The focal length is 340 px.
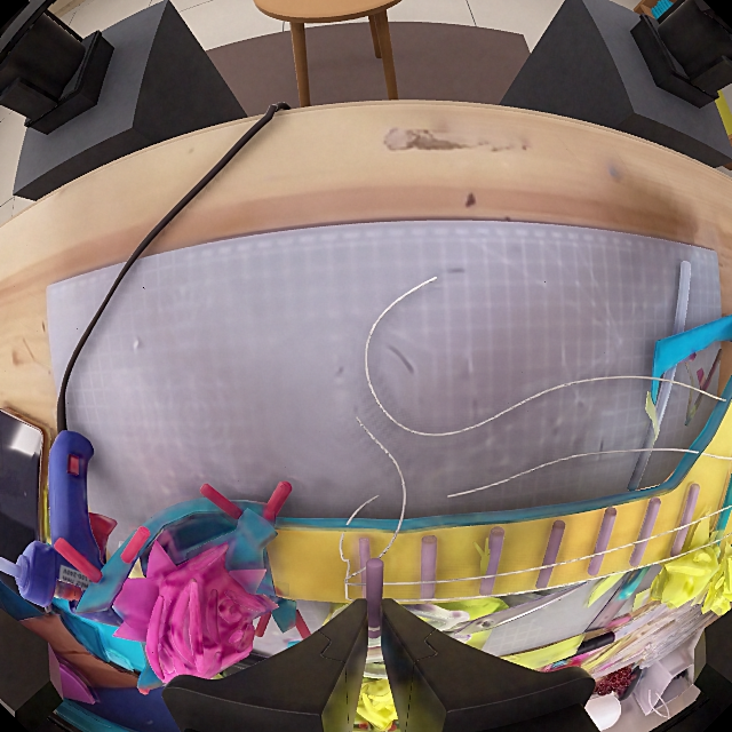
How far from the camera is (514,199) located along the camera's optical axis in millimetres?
143

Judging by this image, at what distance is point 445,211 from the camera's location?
144 millimetres

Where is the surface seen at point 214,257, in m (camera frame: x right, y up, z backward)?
(-0.072, 0.051, -0.147)

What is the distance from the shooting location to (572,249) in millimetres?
143

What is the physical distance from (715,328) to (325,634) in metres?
0.26

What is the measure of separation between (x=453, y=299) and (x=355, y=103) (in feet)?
0.37

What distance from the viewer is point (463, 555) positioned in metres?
0.14

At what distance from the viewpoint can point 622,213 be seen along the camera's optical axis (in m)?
0.14

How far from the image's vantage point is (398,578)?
0.15m

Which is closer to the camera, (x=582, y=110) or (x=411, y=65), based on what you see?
(x=582, y=110)

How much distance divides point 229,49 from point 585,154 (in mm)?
1293

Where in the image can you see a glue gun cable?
(253, 130)

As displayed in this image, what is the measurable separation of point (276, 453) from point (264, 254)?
9.5 cm

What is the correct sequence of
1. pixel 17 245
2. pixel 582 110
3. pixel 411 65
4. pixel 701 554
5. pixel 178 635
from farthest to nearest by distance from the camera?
pixel 411 65 > pixel 582 110 > pixel 17 245 > pixel 701 554 > pixel 178 635

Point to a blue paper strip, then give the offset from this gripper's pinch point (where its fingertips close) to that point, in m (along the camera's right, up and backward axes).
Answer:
[718,329], offset (0.226, 0.108, -0.038)

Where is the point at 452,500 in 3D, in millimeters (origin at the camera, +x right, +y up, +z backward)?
(44, -69, -164)

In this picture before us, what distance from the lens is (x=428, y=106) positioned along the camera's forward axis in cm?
13.6

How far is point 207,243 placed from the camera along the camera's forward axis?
148mm

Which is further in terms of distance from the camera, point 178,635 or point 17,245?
point 17,245
